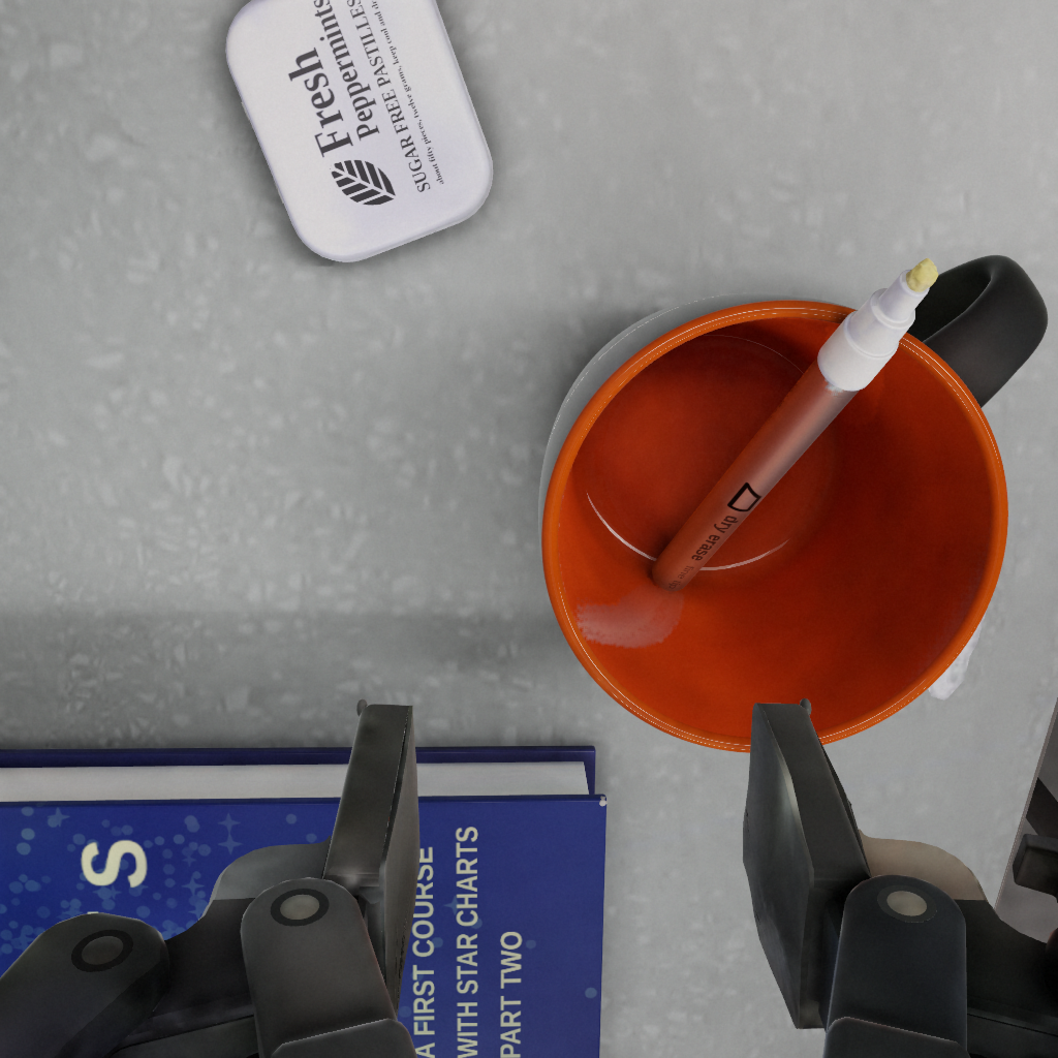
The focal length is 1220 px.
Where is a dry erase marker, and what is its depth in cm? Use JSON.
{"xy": [838, 385], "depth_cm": 21.8}
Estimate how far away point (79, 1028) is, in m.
0.11
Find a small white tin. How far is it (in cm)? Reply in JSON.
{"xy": [396, 123], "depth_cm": 27.5}
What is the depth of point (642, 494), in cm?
30.5
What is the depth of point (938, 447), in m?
0.25
